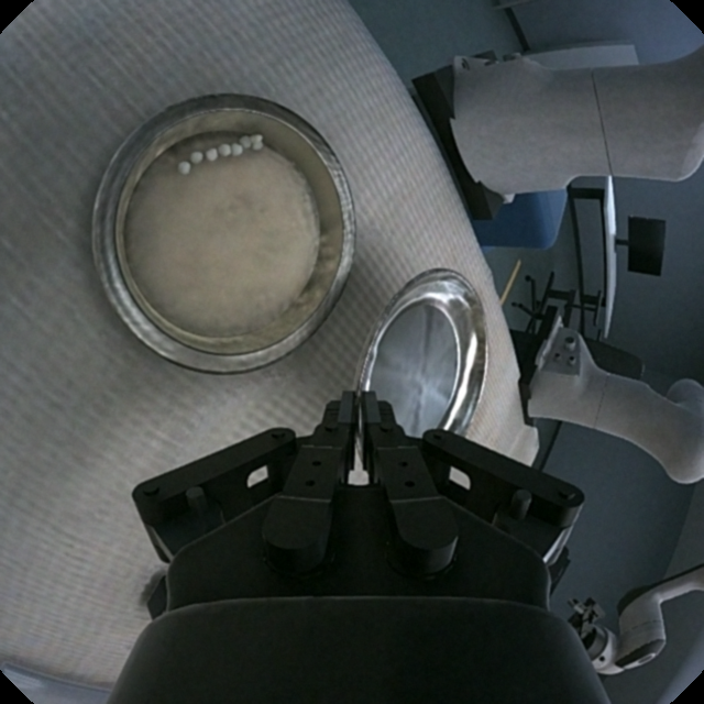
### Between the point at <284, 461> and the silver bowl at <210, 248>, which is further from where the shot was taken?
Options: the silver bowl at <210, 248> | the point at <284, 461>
the silver bowl at <210, 248>

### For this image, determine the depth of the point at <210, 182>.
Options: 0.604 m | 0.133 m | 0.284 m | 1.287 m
0.133 m

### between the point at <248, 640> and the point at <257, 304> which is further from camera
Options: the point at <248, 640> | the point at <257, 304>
the point at <257, 304>

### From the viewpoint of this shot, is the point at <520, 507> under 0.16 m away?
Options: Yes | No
Yes

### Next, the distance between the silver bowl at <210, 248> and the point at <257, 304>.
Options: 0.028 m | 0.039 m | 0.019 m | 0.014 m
0.039 m

